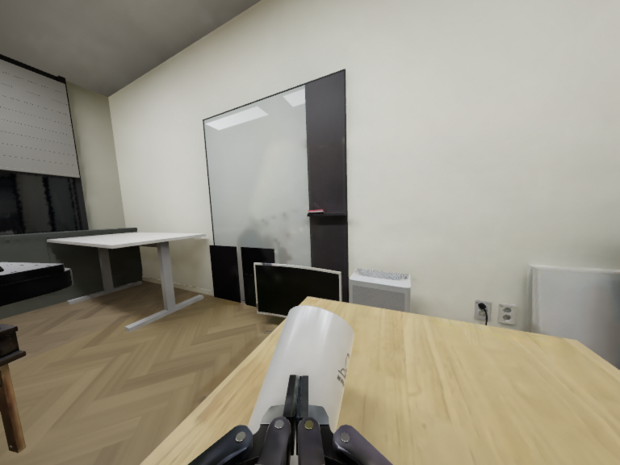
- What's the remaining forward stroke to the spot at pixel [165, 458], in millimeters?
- 47 millimeters
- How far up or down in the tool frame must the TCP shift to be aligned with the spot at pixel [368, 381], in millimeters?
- 78 millimeters down
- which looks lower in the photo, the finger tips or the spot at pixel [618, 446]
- the spot at pixel [618, 446]
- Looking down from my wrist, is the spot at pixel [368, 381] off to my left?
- no
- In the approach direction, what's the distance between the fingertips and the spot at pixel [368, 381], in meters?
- 0.121 meters
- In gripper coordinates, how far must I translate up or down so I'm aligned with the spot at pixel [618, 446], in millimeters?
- 84 millimeters down
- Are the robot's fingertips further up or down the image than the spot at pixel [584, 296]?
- down
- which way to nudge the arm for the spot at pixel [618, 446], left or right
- right
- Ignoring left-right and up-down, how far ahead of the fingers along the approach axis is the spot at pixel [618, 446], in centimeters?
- 4.3 centimeters
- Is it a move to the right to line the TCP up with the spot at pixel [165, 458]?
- no
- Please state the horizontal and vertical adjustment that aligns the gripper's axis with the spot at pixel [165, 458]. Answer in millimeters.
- 132 millimeters left, 99 millimeters down
